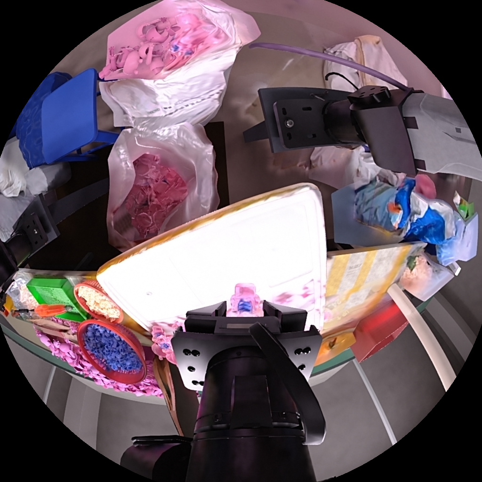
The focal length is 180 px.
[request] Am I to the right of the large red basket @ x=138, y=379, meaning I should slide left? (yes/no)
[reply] yes
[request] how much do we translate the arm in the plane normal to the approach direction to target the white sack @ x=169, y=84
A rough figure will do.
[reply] left: 14 cm, up: 36 cm
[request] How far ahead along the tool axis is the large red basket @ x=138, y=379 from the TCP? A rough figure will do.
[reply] 7 cm
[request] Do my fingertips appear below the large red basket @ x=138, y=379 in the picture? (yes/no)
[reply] no
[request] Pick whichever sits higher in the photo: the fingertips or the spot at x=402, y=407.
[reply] the fingertips
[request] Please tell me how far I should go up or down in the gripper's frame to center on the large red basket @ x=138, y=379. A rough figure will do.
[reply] down: 33 cm
